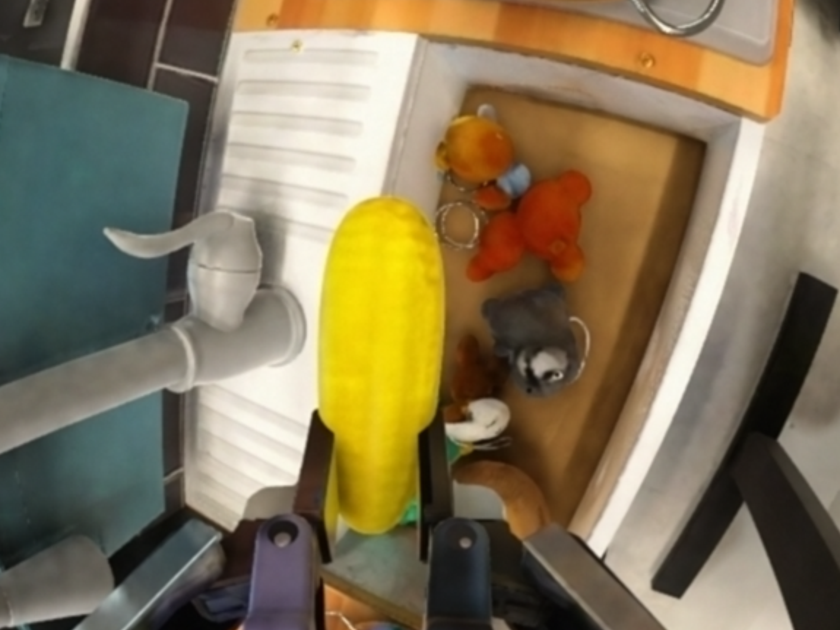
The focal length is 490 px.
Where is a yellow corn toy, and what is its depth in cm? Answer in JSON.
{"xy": [368, 266], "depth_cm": 11.3}
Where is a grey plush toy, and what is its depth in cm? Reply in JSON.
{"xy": [547, 354], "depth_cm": 24.9}
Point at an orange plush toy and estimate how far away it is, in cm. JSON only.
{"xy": [479, 155], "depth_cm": 24.6}
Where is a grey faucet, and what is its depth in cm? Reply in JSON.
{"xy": [88, 383], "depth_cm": 14.9}
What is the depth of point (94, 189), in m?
0.158
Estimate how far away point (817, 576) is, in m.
0.336
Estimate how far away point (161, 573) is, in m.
0.082
